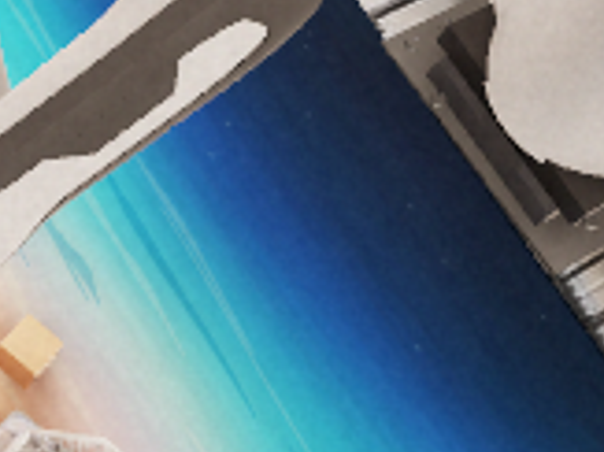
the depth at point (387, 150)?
About 46.6 inches.
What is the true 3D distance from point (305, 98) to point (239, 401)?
9.8 inches or so.
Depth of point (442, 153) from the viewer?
That's 47.3 inches.
